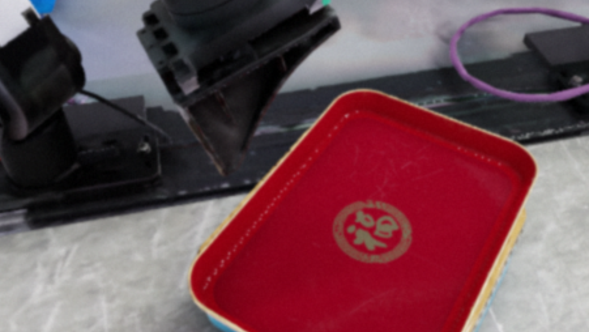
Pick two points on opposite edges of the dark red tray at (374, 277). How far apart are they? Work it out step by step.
Physical size ~ 16.8 cm
Opposite edges: (260, 184), (481, 295)
Size in pixels = sqrt((481 - 260)**2 + (295 - 184)**2) = 247 px
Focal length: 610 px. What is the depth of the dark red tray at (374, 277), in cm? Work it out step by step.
Depth = focal length * physical size / size in pixels = 610 * 16.8 / 247 = 41.5 cm
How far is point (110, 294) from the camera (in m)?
0.480
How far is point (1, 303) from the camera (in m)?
0.475
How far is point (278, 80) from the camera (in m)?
0.350
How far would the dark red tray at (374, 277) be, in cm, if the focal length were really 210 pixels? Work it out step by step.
Depth = focal length * physical size / size in pixels = 210 * 16.8 / 247 = 14.3 cm
